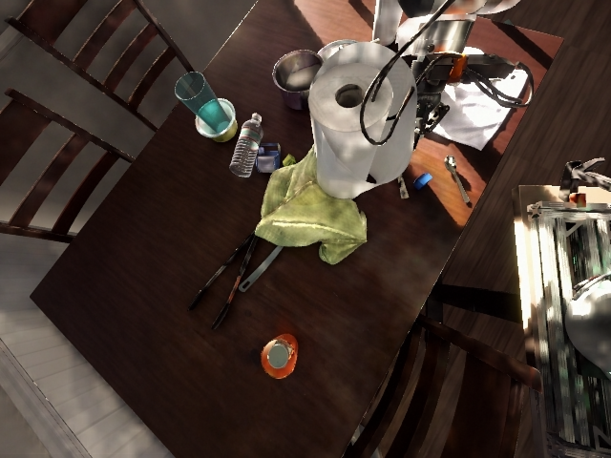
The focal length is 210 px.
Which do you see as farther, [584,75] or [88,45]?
[584,75]

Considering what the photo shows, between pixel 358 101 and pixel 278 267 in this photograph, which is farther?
pixel 278 267

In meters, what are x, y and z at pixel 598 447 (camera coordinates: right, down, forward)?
(0.525, 0.393, 0.371)

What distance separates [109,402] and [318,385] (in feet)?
1.800

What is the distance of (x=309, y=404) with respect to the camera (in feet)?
1.591

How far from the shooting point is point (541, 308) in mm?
442

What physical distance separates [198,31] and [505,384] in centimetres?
186.5

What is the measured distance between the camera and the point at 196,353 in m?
0.546

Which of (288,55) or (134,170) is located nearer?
(288,55)

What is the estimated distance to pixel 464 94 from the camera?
598mm

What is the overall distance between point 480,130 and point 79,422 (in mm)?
1227

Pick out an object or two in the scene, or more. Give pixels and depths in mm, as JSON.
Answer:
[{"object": "green cloth", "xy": [323, 215], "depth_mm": 521}, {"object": "chair", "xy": [54, 16], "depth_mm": 731}, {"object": "clear water bottle", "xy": [246, 147], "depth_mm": 594}, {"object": "tape dispenser", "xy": [271, 165], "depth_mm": 592}]

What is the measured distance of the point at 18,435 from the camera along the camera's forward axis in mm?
407

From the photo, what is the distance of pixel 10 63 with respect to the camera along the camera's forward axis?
0.748 meters

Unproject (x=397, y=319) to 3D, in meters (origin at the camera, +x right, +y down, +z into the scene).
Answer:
(0.222, 0.217, 0.498)

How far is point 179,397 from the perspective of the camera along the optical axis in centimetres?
52.8

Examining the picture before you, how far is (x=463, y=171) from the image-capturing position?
1.815ft

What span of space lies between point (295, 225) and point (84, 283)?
2.277 ft
